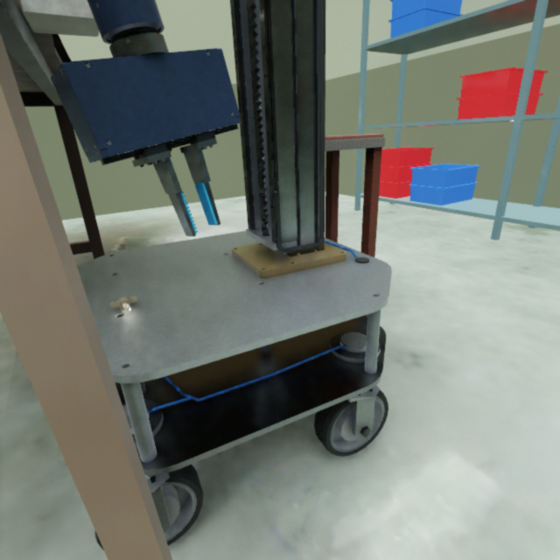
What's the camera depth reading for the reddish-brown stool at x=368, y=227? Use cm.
~105.1 cm

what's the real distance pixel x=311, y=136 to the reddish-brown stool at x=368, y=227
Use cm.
~48.8 cm

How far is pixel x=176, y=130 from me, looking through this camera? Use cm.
~34.1 cm

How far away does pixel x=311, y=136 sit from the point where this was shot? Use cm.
~62.1 cm

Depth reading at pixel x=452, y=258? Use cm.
~183.2 cm

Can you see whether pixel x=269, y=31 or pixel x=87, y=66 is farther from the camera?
pixel x=269, y=31

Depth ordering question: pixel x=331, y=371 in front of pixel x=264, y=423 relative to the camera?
nope

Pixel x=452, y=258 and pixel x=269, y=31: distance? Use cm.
~163.5 cm

